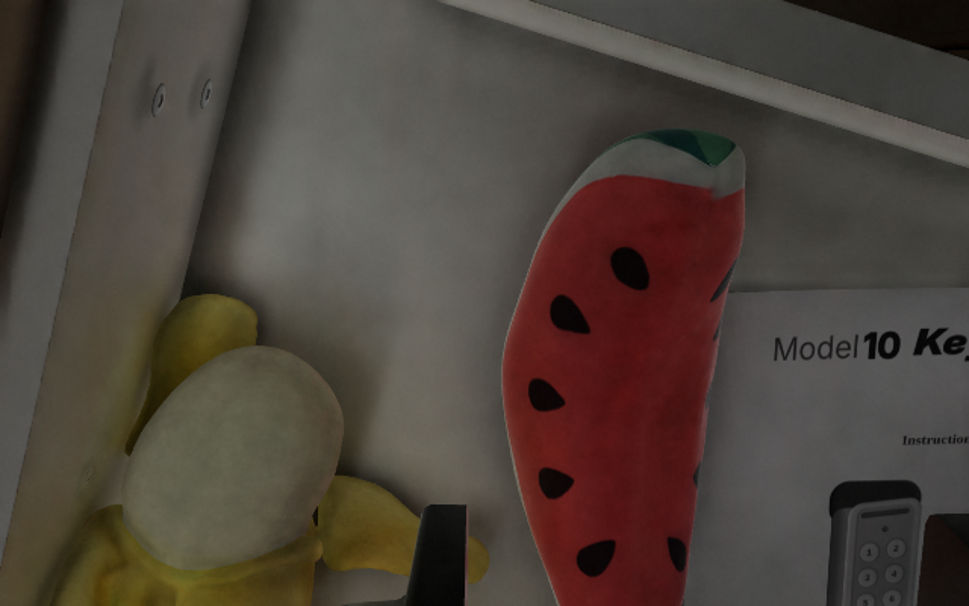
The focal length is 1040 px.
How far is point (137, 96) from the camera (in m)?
0.205
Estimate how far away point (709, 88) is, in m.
0.276
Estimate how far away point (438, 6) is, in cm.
27.2
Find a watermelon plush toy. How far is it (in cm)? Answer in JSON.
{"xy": [668, 258], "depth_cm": 22.3}
